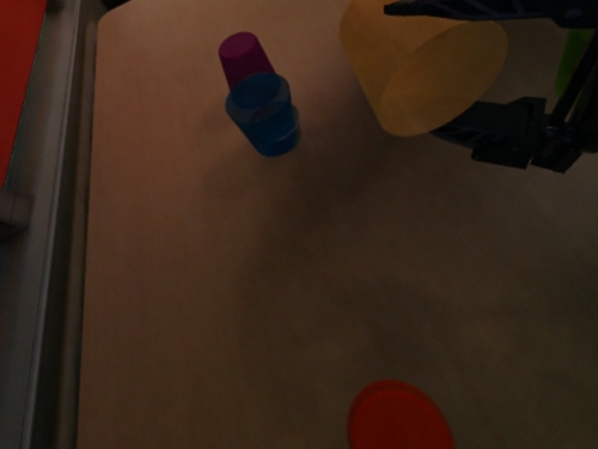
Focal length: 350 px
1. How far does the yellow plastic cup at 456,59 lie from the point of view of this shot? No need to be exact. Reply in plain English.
That's 23 centimeters.
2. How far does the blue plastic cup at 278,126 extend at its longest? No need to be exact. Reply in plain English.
I make the blue plastic cup at 278,126 about 10 centimeters.
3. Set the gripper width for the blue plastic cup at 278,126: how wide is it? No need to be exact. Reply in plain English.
About 7 centimeters, judging by the image.
